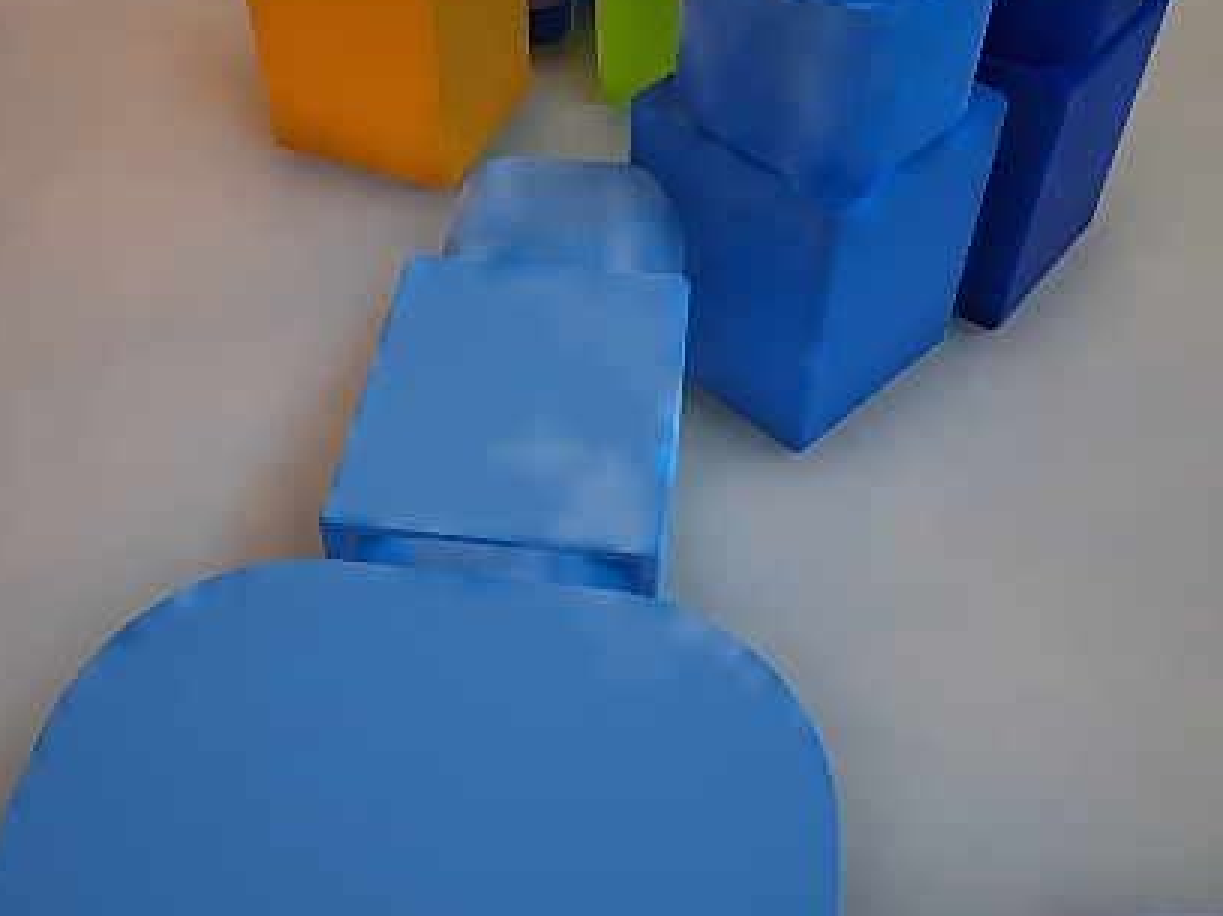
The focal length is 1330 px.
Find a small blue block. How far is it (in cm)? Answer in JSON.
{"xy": [497, 391], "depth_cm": 12.9}
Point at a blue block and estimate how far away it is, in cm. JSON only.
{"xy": [845, 244], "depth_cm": 14.1}
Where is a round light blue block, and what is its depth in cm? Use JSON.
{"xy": [353, 770], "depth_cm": 10.2}
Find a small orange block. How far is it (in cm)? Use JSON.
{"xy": [380, 37], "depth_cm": 18.5}
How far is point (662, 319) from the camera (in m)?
0.14
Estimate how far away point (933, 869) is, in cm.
12.9
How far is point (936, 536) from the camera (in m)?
0.16
